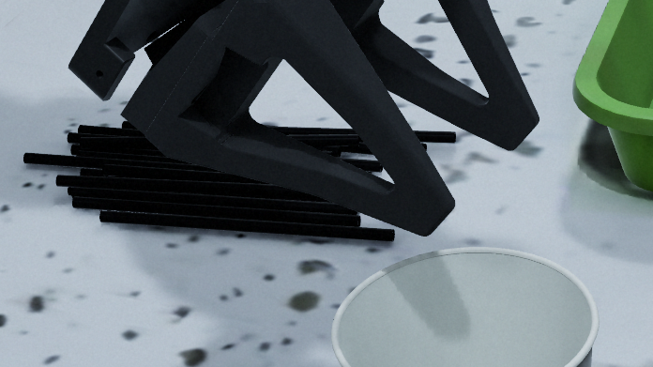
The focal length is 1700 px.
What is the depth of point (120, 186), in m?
0.685
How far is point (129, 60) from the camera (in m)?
0.445
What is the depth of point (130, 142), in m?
0.715
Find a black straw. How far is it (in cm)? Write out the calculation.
Position in the image: (242, 226)
Opposite edges: (99, 216), (394, 235)
Apparent span = sqrt((394 - 99)^2 + (235 - 216)^2) = 296 px
True span: about 12.0 cm
Distance = focal length * true span / apparent span = 1700 * 12.0 / 296 = 68.9 cm
